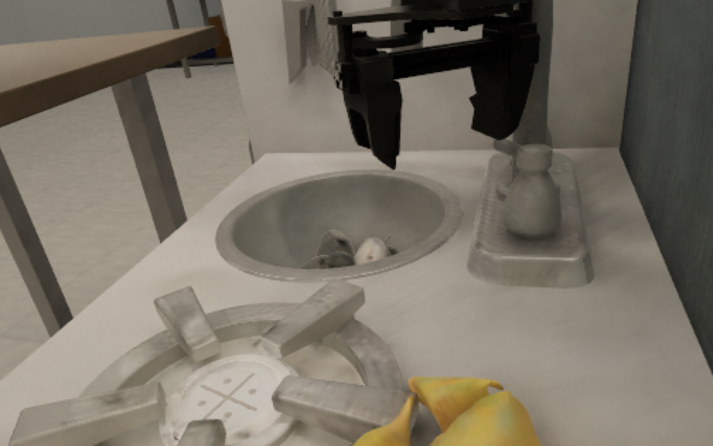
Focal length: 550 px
Tell me the distance between the tap handle located at (535, 218) and the point at (662, 150).
Answer:
Roughly 86 mm in a straight line.
From the camera, how far is the point at (120, 332)?
Answer:
The point at (120, 332) sits about 271 mm away.
How far off is the tap handle located at (535, 218) from whoever took this picture?
Answer:
I'd estimate 270 mm.
Using depth, how far is the point at (425, 177) from the sink bowl located at (340, 201)?
Answer:
My estimate is 70 mm.
